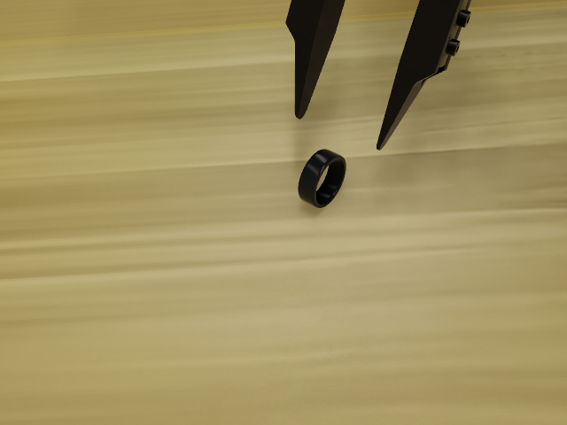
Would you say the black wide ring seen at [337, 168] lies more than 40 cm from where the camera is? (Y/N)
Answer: N.
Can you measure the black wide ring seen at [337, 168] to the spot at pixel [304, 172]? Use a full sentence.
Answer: Going straight from the black wide ring seen at [337, 168] to the spot at pixel [304, 172] covers 2.0 cm.
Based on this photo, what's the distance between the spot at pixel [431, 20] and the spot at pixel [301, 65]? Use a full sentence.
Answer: The distance of the spot at pixel [431, 20] from the spot at pixel [301, 65] is about 5.1 cm.
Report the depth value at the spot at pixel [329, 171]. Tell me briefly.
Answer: The depth of the spot at pixel [329, 171] is 27.9 cm.
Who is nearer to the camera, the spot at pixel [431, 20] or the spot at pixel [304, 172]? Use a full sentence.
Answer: In this photo, of the spot at pixel [431, 20] and the spot at pixel [304, 172], the one closer to the camera is the spot at pixel [431, 20].
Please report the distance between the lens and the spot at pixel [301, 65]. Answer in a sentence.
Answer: The distance from the camera to the spot at pixel [301, 65] comes out to 24.8 cm.
